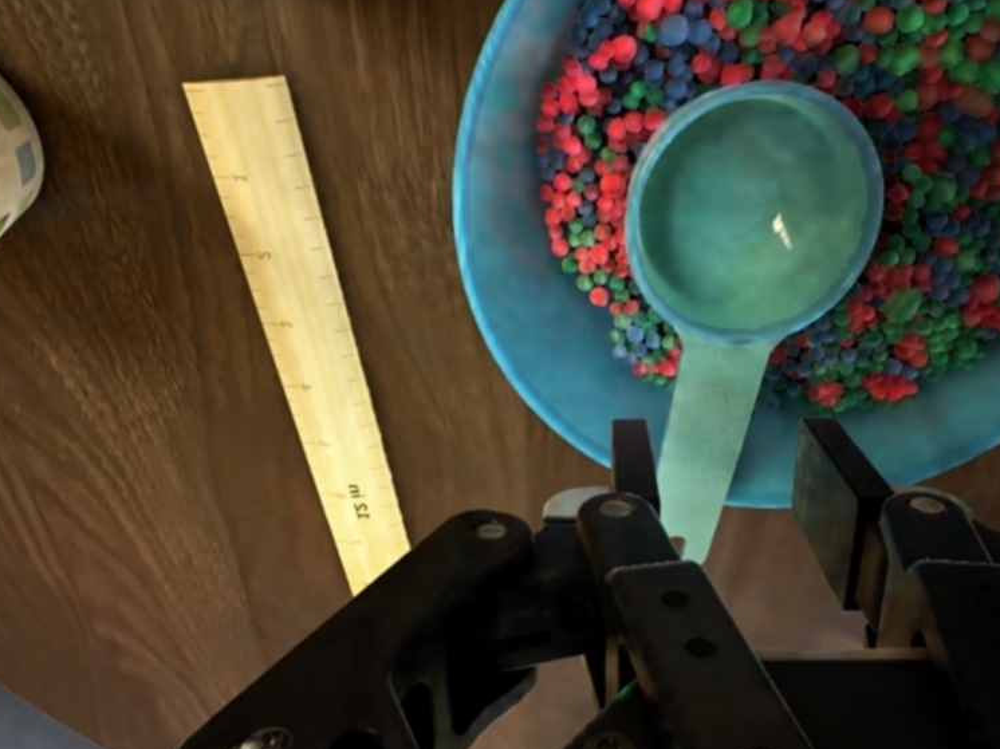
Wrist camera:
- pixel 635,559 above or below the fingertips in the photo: below
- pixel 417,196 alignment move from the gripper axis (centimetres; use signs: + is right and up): -7.9, 3.9
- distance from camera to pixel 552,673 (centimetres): 39.5
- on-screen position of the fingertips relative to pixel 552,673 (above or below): above
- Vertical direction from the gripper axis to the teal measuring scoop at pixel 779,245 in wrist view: up
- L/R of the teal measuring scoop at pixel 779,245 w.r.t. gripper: right
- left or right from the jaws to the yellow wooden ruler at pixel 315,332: left
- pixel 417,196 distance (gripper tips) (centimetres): 14.3
